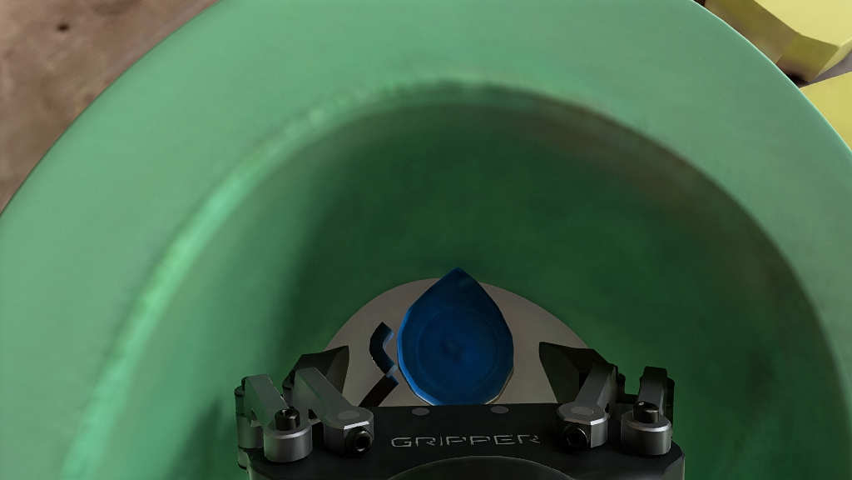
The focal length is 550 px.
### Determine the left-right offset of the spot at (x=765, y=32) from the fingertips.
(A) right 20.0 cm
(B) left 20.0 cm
(A) right 20.0 cm

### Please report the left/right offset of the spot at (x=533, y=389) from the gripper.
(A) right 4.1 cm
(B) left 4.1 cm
(A) right 4.1 cm

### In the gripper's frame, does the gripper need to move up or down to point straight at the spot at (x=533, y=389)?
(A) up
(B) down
(B) down

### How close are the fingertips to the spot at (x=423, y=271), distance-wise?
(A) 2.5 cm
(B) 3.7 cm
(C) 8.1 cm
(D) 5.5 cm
(B) 3.7 cm

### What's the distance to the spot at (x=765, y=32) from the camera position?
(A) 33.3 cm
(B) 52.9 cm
(A) 33.3 cm

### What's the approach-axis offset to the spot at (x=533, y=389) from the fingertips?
0.7 cm

